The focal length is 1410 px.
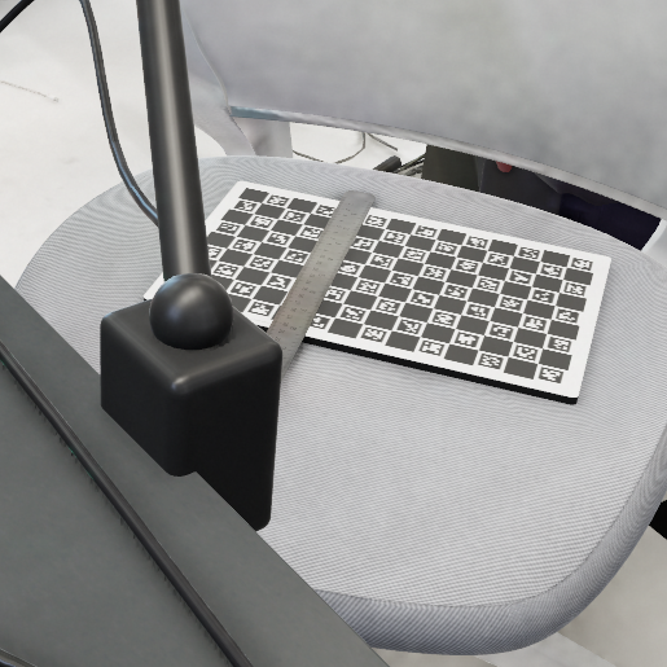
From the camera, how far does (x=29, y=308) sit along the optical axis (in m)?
0.53

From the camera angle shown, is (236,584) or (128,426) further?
(128,426)

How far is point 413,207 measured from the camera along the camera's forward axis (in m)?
1.12

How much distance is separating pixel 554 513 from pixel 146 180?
45.1 centimetres

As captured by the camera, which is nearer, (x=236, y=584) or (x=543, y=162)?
(x=236, y=584)

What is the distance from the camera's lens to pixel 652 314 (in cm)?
99.6

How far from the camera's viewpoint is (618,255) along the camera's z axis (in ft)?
3.55

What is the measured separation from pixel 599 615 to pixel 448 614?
66.3cm

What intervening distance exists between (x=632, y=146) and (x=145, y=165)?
3.854 ft

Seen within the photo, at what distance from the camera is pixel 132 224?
1043 millimetres

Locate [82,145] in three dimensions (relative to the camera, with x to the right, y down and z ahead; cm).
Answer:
(-38.6, -28.9, 214.4)

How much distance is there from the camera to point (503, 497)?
32.70 inches

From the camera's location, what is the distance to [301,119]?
1.17 m

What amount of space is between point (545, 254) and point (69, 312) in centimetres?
36.2

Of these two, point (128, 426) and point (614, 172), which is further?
point (614, 172)

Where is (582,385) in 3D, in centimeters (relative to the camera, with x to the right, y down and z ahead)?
(16.3, 3.4, 93.0)

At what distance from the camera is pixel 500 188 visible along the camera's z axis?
1.44 metres
